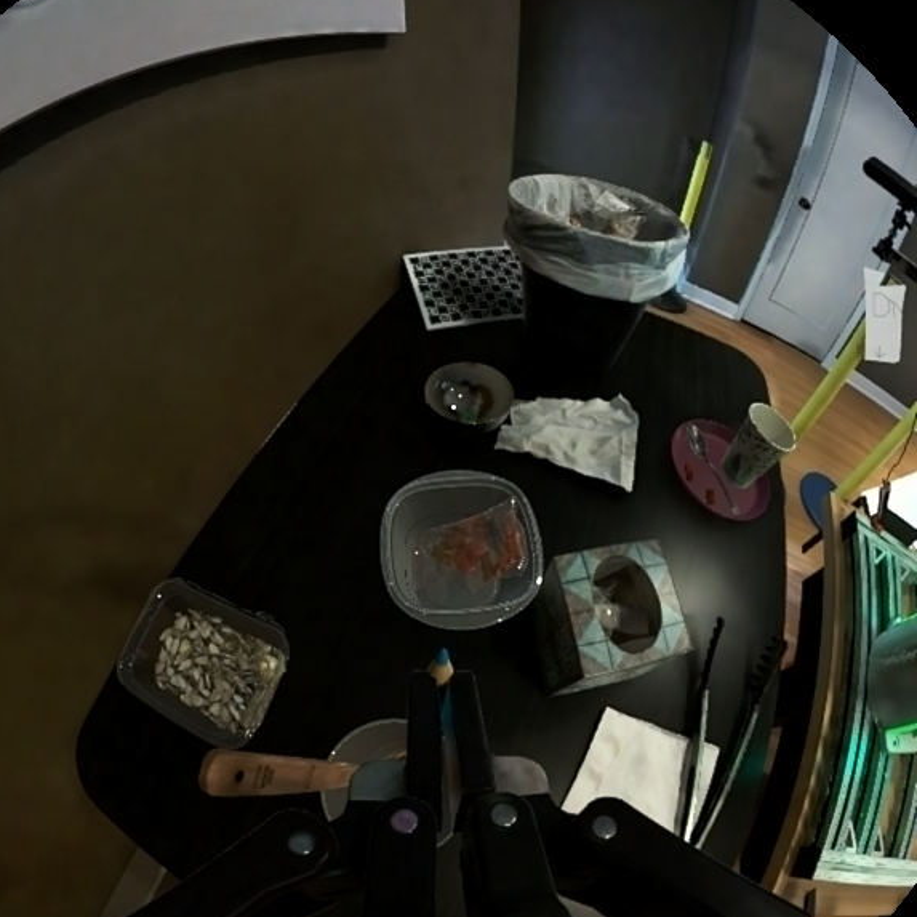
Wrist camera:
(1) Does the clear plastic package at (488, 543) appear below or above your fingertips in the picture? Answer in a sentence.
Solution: In the picture, the clear plastic package at (488, 543) is above the fingertips.
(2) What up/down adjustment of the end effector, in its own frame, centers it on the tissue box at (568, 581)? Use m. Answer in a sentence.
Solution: In the gripper's own frame, the vertical correction needed to align with the tissue box at (568, 581) is 0.11 m down.
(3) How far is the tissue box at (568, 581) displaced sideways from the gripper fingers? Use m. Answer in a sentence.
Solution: The left/right gap between the gripper fingers and the tissue box at (568, 581) measures 0.13 m to the right.
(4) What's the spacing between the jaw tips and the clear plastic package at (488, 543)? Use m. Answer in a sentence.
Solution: The gap from the gripper tips to the clear plastic package at (488, 543) is around 0.34 m.
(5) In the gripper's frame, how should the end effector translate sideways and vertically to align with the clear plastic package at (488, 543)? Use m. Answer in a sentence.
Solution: The sideways and vertical offset from the gripper's axis to the clear plastic package at (488, 543) is 0.08 m to the right and 0.12 m down.
